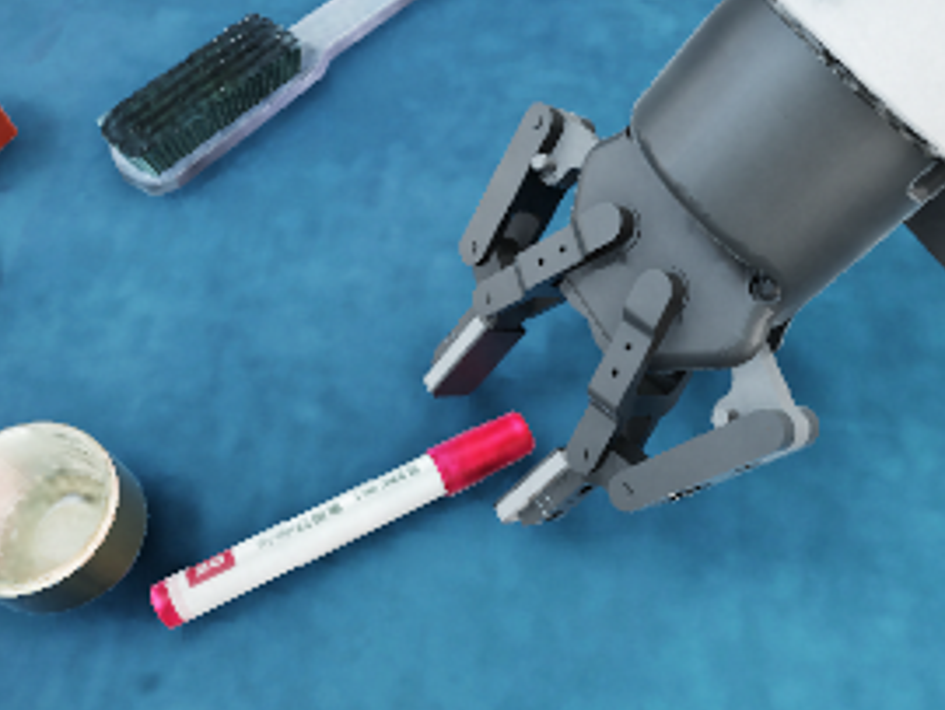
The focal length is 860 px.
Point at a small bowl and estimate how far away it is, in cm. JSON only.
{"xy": [54, 498], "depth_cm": 31.6}
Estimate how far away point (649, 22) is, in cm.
43.7
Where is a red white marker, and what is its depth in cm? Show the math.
Location: (264, 550)
Endpoints: (157, 609), (437, 469)
Size in the image = √((437 − 157)² + (609 − 469)²) = 313 px
True size ≈ 10.4 cm
Depth = focal length × true size ÷ size in the image = 860 × 10.4 ÷ 313 = 28.6 cm
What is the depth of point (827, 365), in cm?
34.9
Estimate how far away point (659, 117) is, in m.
0.221
